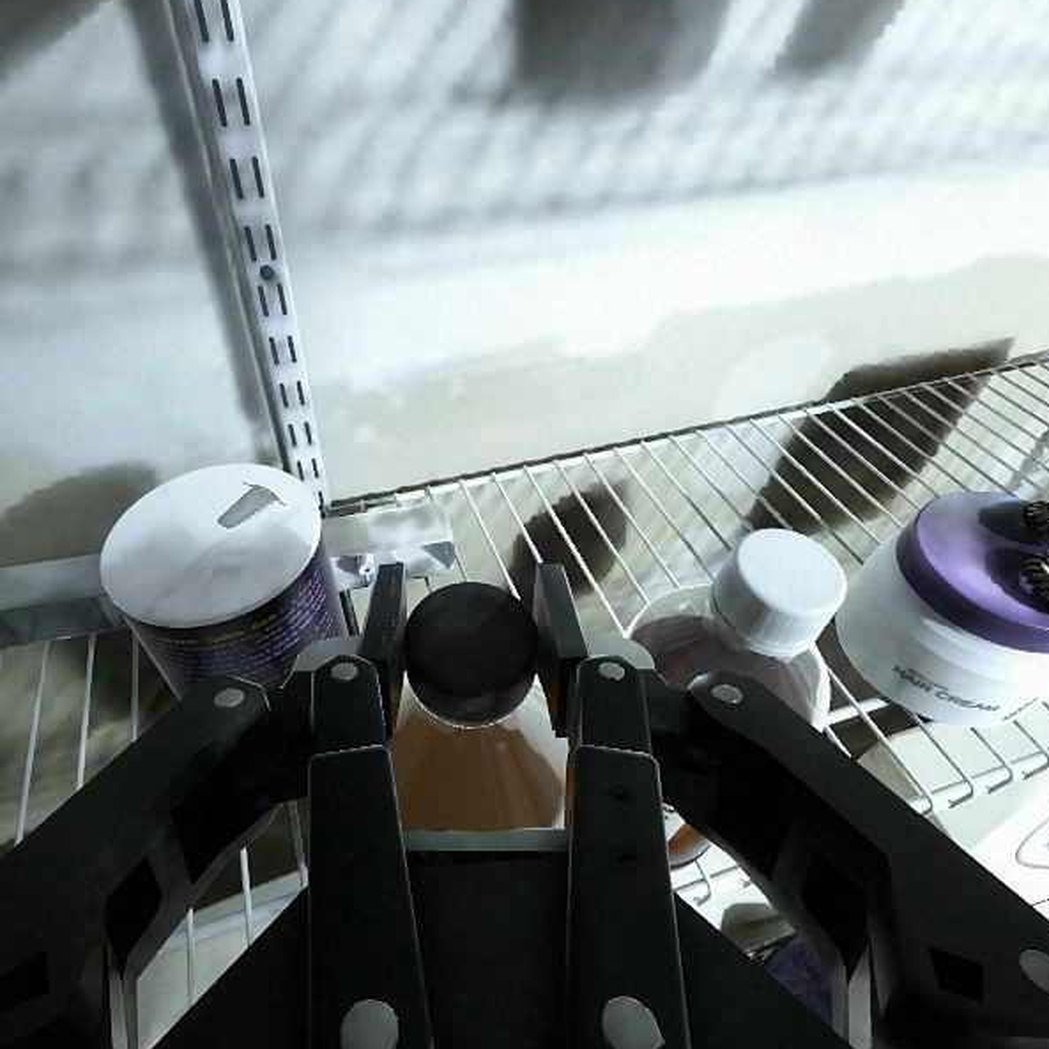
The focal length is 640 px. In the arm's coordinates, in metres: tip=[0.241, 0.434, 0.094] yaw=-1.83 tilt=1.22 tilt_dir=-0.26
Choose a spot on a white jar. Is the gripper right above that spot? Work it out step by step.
White jar: at (903, 644)
Spot straight below the gripper: (467, 641)
Error right in the picture: about 0.230 m
Error up in the picture: about 0.085 m
Picture right, in the arm's axes = (cos(yaw), sin(yaw)) = (cos(-1.83), sin(-1.83)) = (-0.256, -0.967)
Picture up, in the arm's axes = (-sin(yaw), cos(yaw)) = (0.967, -0.256)
Move = error right * picture right + error up * picture up = 0.230 * (-0.256, -0.967) + 0.085 * (0.967, -0.256) = (0.023, -0.244) m
New position = tip + move = (0.241, 0.434) + (0.023, -0.244) = (0.264, 0.190) m
Length of the move = sqrt(0.023^2 + (-0.244)^2) = 0.245 m
Lined up (within 0.02 m)? 0.245 >= 0.02, so no
